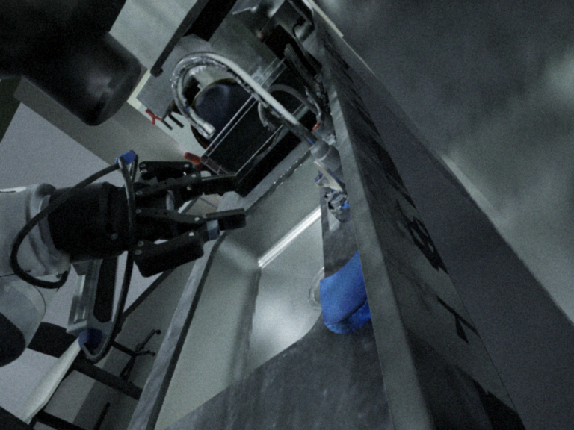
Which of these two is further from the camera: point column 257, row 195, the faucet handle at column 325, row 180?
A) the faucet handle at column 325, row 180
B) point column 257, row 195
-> B) point column 257, row 195
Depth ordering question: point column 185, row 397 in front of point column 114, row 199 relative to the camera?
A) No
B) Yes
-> A) No
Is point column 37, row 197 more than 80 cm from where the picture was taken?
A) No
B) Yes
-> A) No
